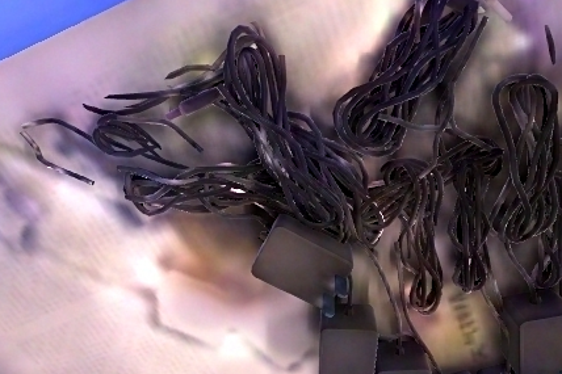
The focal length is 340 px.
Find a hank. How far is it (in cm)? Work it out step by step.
Location: (453, 0)
Endpoints: (384, 50), (434, 87)
Size in pixels = √((434 - 384)² + (87 - 50)²) = 62 px
True size ≈ 2.9 cm
Depth = focal length · true size / size in pixels = 340 · 2.9 / 62 = 15.9 cm
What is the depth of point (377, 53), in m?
0.162
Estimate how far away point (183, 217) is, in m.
0.194
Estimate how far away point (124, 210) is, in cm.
19.2
